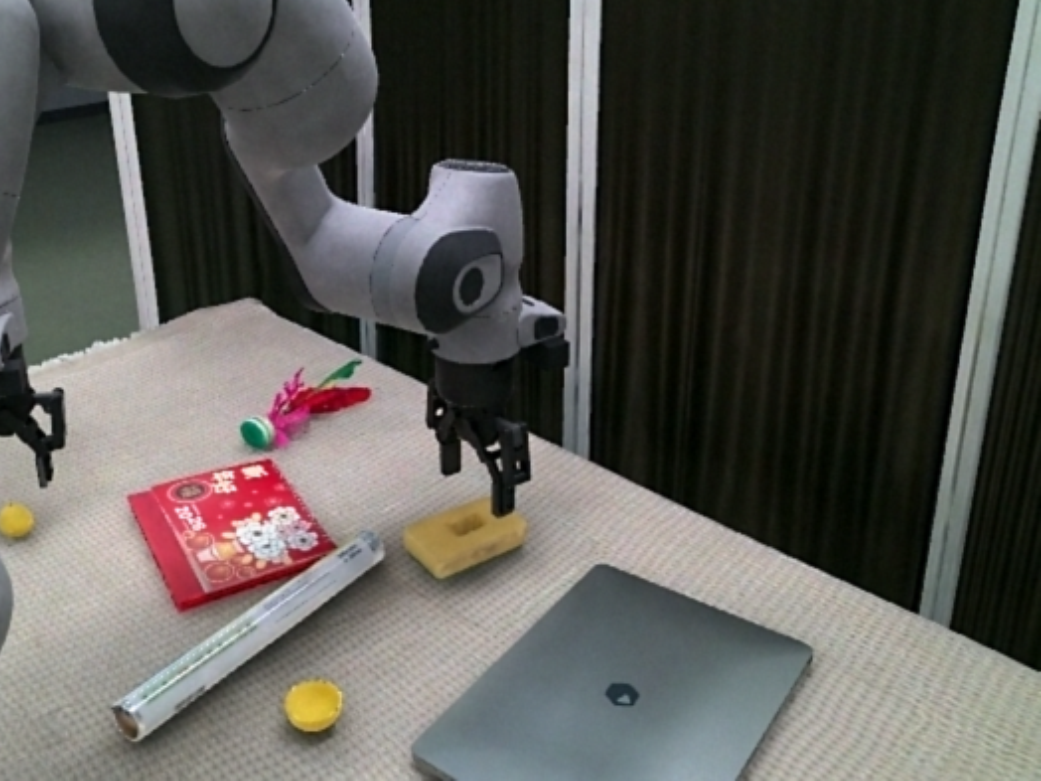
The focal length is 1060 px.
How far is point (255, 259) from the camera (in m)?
1.83
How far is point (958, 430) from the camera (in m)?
1.28
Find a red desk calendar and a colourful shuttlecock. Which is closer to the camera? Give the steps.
Red desk calendar: pixel (231, 545), depth ≈ 106.9 cm
Colourful shuttlecock: pixel (306, 400), depth ≈ 134.4 cm
Depths: 106.9 < 134.4
Answer: red desk calendar
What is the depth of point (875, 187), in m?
1.23
